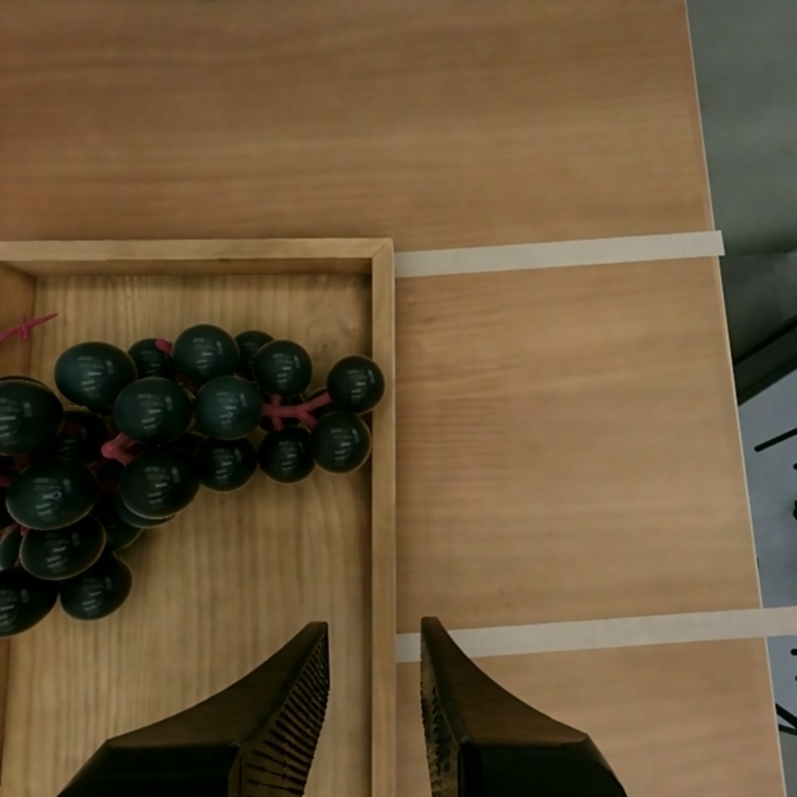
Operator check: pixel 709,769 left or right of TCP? Right, as far as I can tell.
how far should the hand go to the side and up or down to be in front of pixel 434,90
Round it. Needs 2 cm to the right and 22 cm up to point at pixel 434,90.
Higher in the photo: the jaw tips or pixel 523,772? The jaw tips are higher in the photo.
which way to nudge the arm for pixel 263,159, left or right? I'm going with left.
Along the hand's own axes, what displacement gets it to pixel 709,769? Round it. The fingertips will meet pixel 709,769 after a gripper-frame move of 13 cm to the right, 7 cm down and 4 cm forward.
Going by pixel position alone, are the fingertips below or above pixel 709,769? The fingertips appear above pixel 709,769 in the picture.
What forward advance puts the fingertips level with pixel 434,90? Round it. Pixel 434,90 is 5 cm ahead.
